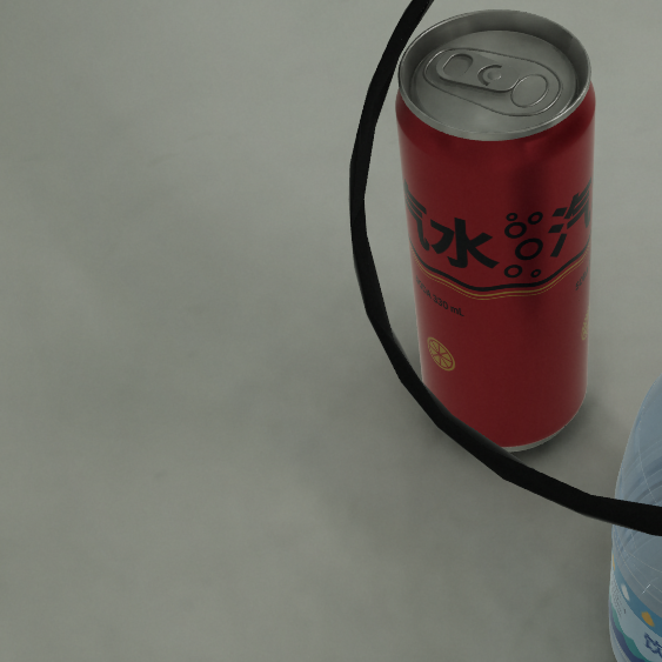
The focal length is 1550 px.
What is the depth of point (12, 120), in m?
0.65
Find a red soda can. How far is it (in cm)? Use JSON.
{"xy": [467, 99], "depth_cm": 43.0}
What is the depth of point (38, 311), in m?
0.58
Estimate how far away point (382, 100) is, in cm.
42.9
